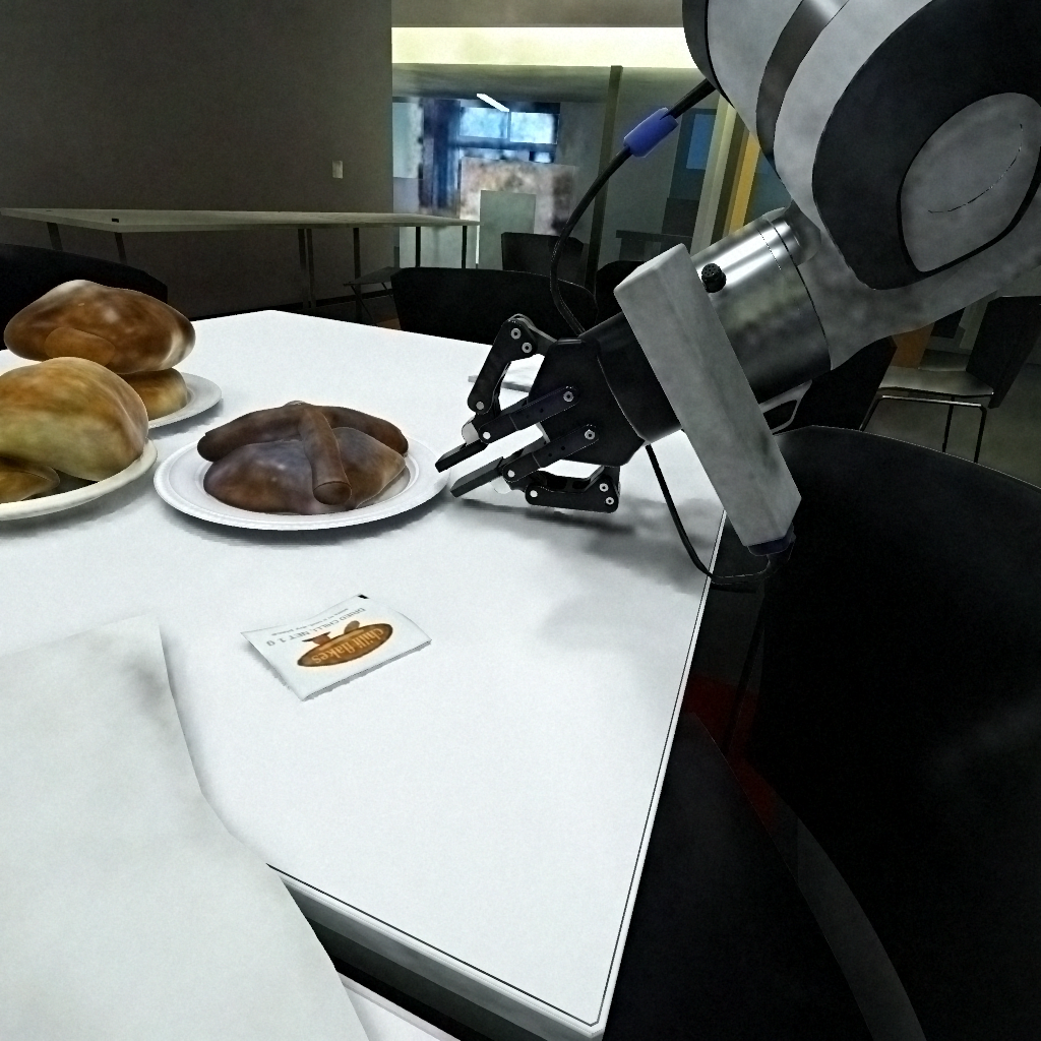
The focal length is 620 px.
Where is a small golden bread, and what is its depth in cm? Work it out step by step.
Location: (89, 397)
Edges: (56, 469), (86, 359)
Apparent size = √((86 − 56)² + (469 − 359)²) = 114 px
Actual size ≈ 7.1 cm
Depth = focal length × actual size ÷ apparent size = 620 × 7.1 ÷ 114 = 38.6 cm
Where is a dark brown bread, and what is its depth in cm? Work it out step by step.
Location: (264, 454)
Edges: (198, 452), (405, 463)
Apparent size = √((405 − 198)² + (463 − 452)²) = 207 px
Actual size ≈ 13.0 cm
Depth = focal length × actual size ÷ apparent size = 620 × 13.0 ÷ 207 = 38.9 cm
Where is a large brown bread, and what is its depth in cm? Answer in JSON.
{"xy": [162, 338], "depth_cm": 48.5}
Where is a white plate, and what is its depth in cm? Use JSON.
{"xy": [204, 390], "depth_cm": 55.9}
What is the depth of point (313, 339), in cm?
82.9
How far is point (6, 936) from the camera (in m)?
0.162
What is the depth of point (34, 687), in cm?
23.4
